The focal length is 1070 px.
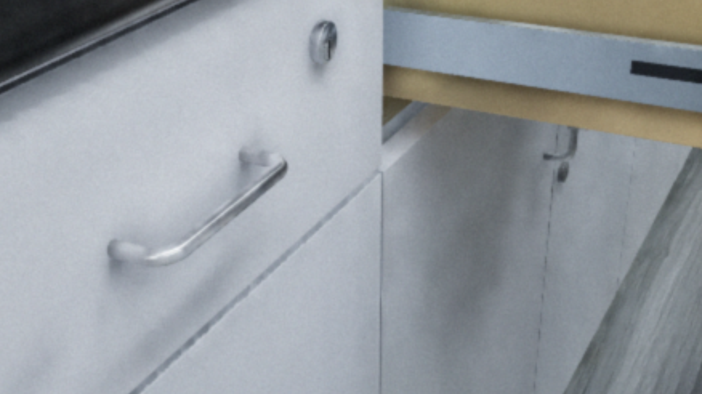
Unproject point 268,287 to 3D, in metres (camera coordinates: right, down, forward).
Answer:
(-0.044, 0.048, 0.564)

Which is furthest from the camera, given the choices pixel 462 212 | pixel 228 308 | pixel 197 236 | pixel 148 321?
pixel 462 212

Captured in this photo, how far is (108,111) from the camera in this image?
410mm

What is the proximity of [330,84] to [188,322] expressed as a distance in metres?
0.16

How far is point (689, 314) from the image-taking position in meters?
1.73

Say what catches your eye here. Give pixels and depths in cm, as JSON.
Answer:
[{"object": "cabinet door", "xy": [641, 207], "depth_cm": 164.4}]

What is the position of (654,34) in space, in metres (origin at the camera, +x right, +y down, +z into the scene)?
(0.167, -0.090, 0.602)

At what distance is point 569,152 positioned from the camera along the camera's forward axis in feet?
3.36

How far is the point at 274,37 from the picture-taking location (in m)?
0.52

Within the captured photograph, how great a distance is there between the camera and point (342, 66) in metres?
0.59

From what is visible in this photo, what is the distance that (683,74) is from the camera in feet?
1.94

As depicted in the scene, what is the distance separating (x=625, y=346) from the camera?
1.65 m

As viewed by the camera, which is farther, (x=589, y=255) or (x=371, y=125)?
(x=589, y=255)

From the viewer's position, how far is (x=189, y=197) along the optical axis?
18.76 inches

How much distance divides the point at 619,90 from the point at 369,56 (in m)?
0.14

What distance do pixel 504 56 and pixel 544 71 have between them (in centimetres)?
2.5

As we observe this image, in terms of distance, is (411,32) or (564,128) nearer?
(411,32)

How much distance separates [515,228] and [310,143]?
1.508 feet
